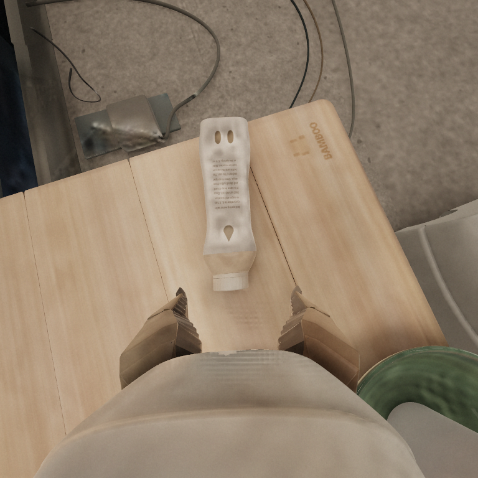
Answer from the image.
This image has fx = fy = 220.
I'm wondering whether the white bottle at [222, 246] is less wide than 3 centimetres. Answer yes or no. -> No
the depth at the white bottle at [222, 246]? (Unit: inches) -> Along the camera's viewing axis, the white bottle at [222, 246] is 8.8 inches out.
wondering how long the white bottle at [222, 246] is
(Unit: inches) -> From one end to the other, the white bottle at [222, 246] is roughly 7.0 inches.
